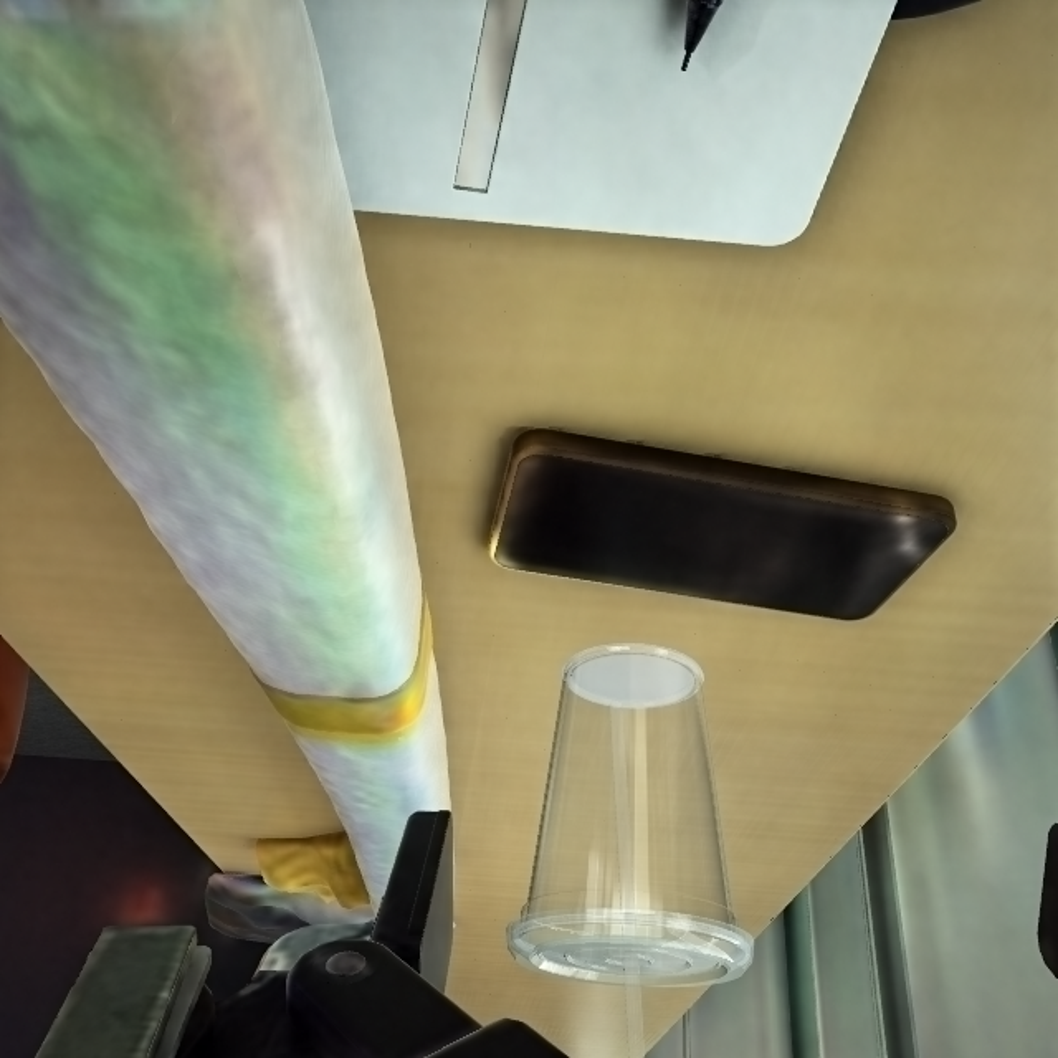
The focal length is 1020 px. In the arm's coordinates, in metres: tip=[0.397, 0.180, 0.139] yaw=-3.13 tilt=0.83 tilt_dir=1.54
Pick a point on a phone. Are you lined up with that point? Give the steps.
Phone: at (832, 529)
Spot straight below the gripper: (705, 211)
Gap right in the image ≈ 0.058 m
Gap up in the image ≈ -0.123 m
Image right, in the arm's axes = (cos(yaw), sin(yaw)) = (cos(-3.13), sin(-3.13)) = (-1.000, -0.012)
Image up, in the arm's axes = (-sin(yaw), cos(yaw)) = (0.012, -1.000)
Move = gap right * image right + gap up * image up = 0.058 * (-1.000, -0.012) + (-0.123) * (0.012, -1.000) = (-0.059, 0.122) m
Goal = tip + move = (0.397, 0.180) + (-0.059, 0.122) = (0.338, 0.302) m
Length of the move = sqrt((-0.059)^2 + 0.122^2) = 0.136 m
Lined up (within 0.02 m)? 0.136 >= 0.02, so no
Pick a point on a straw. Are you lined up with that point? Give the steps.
Straw: at (630, 994)
Spot straight below the gripper: (705, 211)
Gap right in the image ≈ 0.000 m
Gap up in the image ≈ -0.255 m
Image right, in the arm's axes = (cos(yaw), sin(yaw)) = (cos(-3.13), sin(-3.13)) = (-1.000, -0.012)
Image up, in the arm's axes = (-sin(yaw), cos(yaw)) = (0.012, -1.000)
Move = gap right * image right + gap up * image up = 0.000 * (-1.000, -0.012) + (-0.255) * (0.012, -1.000) = (-0.003, 0.255) m
Goal = tip + move = (0.397, 0.180) + (-0.003, 0.255) = (0.394, 0.435) m
Length of the move = sqrt((-0.003)^2 + 0.255^2) = 0.255 m
Lined up (within 0.02 m)? 0.255 >= 0.02, so no
